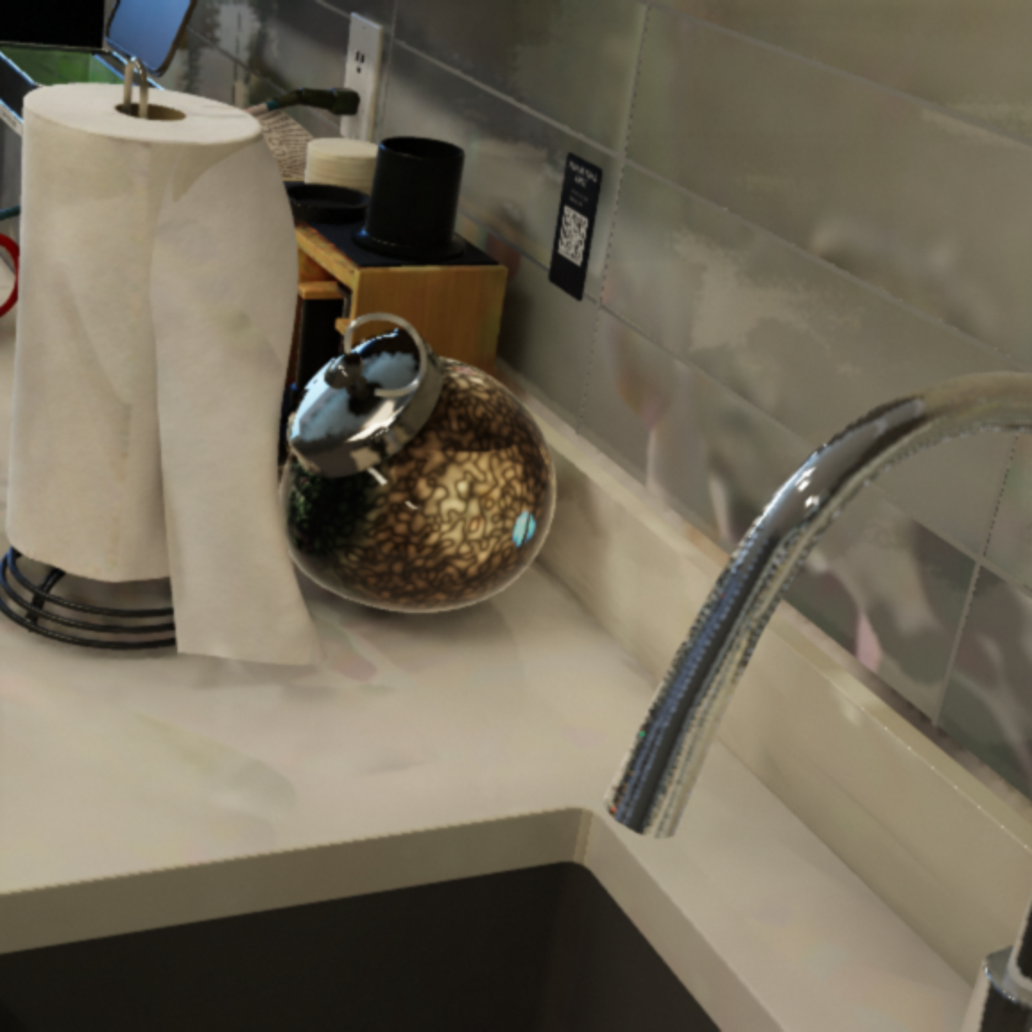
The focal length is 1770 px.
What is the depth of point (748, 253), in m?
1.083
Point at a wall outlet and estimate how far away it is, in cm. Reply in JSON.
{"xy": [371, 34], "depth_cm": 156.3}
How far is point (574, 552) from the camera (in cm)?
126.2
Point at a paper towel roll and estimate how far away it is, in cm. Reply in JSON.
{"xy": [154, 371], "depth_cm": 106.3}
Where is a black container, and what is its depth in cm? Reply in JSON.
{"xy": [434, 174], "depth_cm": 128.5}
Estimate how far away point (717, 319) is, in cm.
111.8
